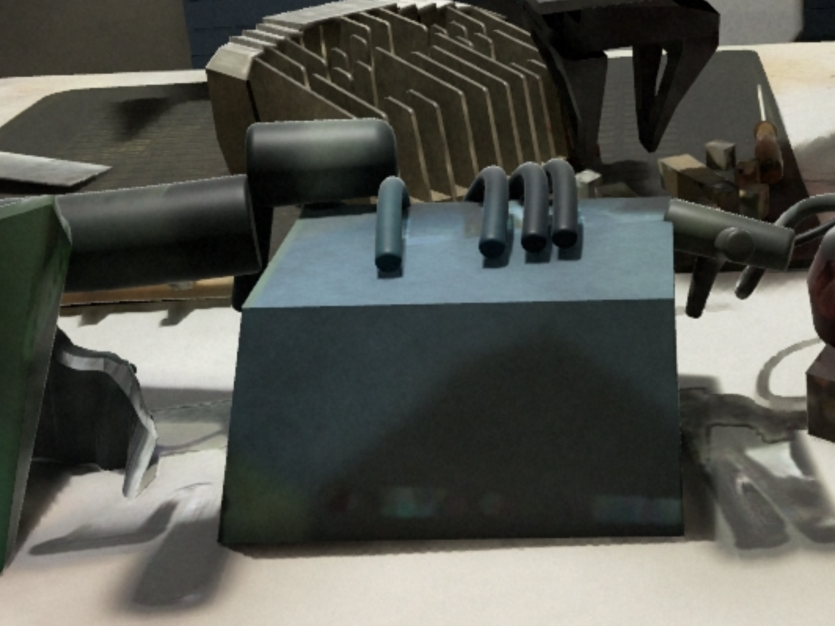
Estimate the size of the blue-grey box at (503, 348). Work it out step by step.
Actual size ≈ 14.5 cm
Edge pixels: (237, 353), (676, 346)
Size in pixels = √((676 − 237)² + (353 − 346)²) = 439 px
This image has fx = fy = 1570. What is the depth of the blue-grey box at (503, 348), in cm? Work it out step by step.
Depth = focal length × actual size ÷ size in pixels = 1570 × 14.5 ÷ 439 = 51.9 cm
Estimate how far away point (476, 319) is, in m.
0.512
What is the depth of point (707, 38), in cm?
72.7
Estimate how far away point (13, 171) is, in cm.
93.1
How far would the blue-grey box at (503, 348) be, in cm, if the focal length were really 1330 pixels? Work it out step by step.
Depth = focal length × actual size ÷ size in pixels = 1330 × 14.5 ÷ 439 = 43.9 cm
